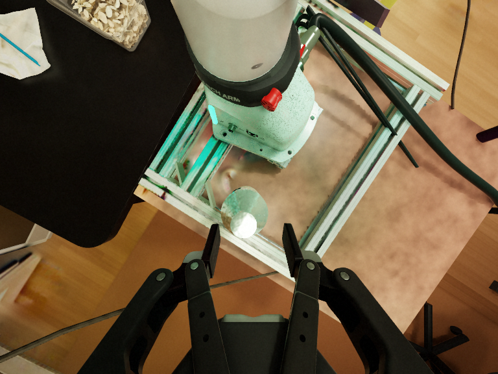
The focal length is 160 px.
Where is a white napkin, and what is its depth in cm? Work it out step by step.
Position in the image: (12, 28)
Edges: (10, 13), (27, 77)
Apparent size = √((27 − 10)² + (77 − 13)²) = 66 px
Physical size ≈ 15.8 cm
Depth = focal length × physical size ÷ apparent size = 160 × 15.8 ÷ 66 = 38.3 cm
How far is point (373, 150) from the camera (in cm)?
32.2
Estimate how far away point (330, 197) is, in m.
0.358
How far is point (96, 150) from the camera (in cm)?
40.6
